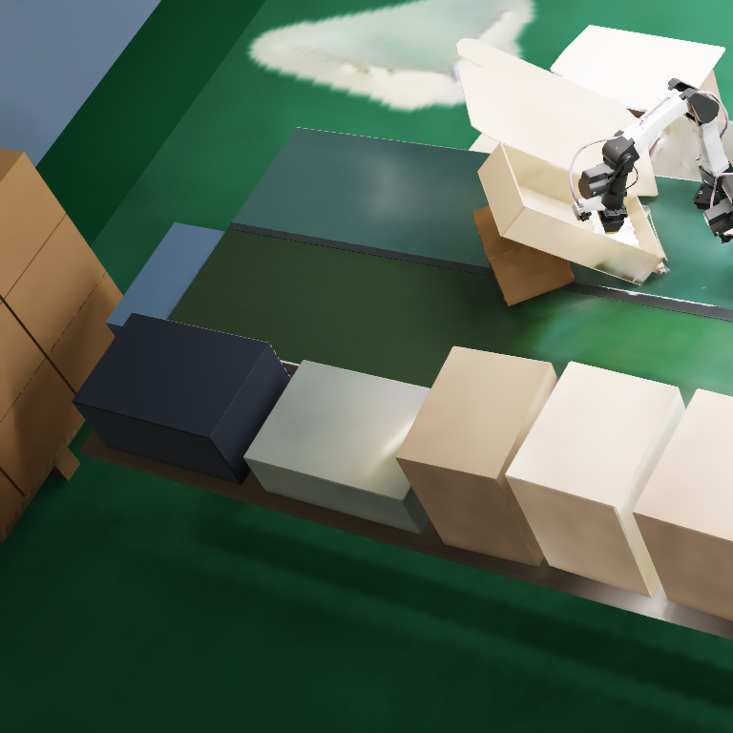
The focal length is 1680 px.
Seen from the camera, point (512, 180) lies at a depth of 4.3 meters.
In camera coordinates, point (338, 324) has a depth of 4.8 meters.
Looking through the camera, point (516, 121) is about 4.5 meters away.
